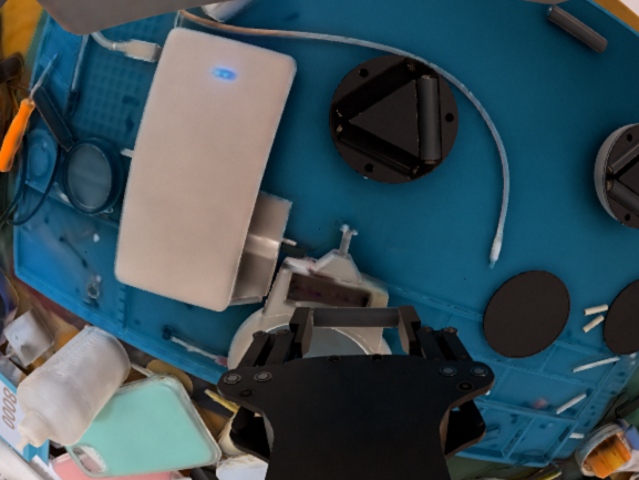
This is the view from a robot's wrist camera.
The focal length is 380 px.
[request] From the camera's point of view, is the white power bank located at column 212, row 100 or the point at column 511, row 358 farther away?
[reply] point at column 511, row 358
[request] How far is the white plastic bottle located at column 70, row 409 from where the picture was taken, in m? Number only.
[reply] 0.202
[request] Estimate the camera's range to the point at column 121, row 257. In m, please. Number only.
[reply] 0.210
